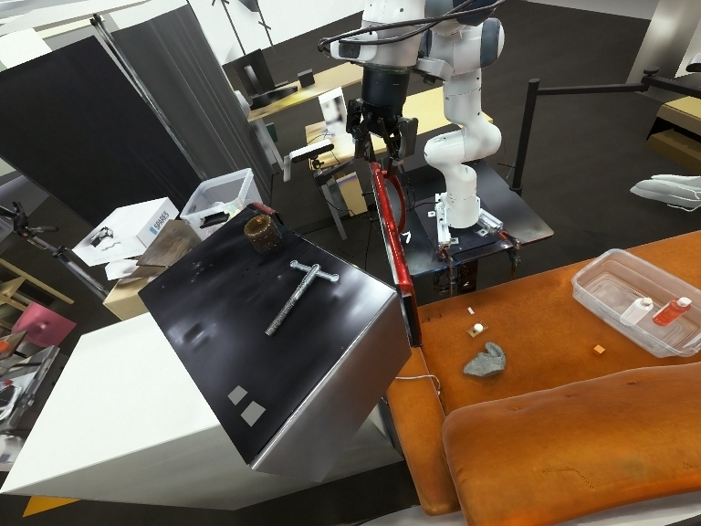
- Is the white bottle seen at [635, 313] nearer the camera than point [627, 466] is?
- no
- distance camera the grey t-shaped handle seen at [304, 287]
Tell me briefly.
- About 50.7 cm.
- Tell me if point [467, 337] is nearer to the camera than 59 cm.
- no
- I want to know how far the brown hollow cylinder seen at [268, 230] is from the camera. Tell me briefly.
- Close to 56.2 cm.
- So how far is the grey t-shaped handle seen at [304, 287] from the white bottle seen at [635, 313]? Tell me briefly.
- Around 129.0 cm.
